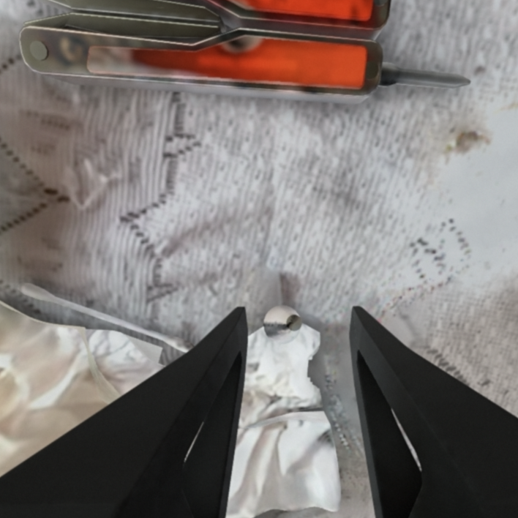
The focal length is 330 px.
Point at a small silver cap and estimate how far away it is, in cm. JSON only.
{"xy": [290, 324], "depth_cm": 12.0}
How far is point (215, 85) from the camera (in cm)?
9.8
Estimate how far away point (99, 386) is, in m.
0.137
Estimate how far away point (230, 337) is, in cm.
8.8
